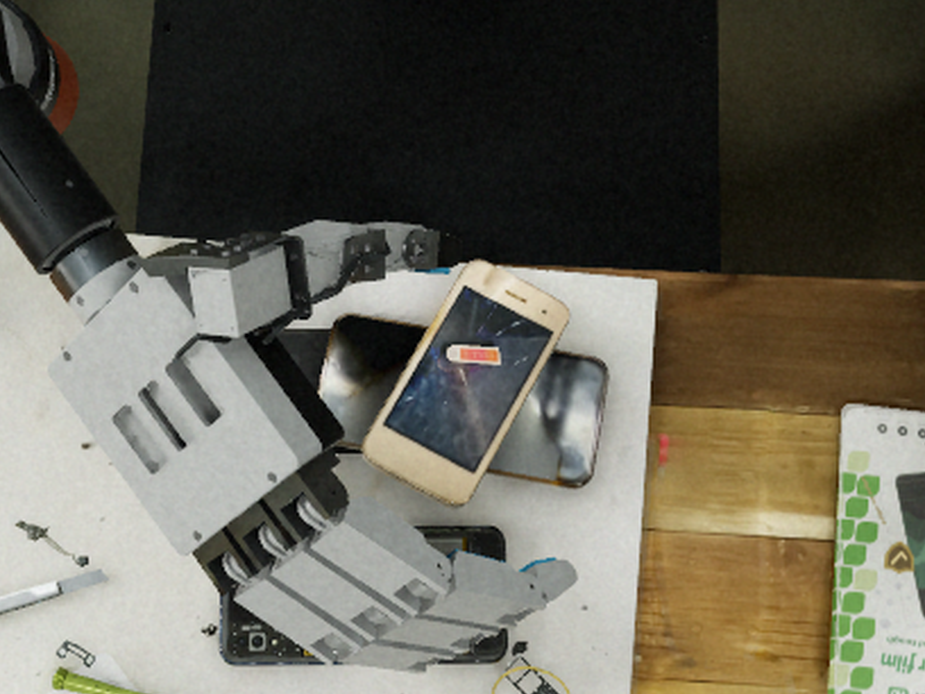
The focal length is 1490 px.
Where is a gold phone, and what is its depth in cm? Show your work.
Position in the image: (431, 409)
Endpoints: (407, 487), (522, 279)
Size in pixels = sqrt((522 - 407)**2 + (487 - 279)**2) = 238 px
True size ~ 13.7 cm
Depth = focal length * true size / size in pixels = 1490 * 13.7 / 238 = 85.8 cm
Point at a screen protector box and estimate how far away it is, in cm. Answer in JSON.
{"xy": [914, 622], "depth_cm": 82.9}
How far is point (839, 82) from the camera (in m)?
1.727
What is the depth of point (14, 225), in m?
0.687
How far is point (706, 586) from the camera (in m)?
0.850
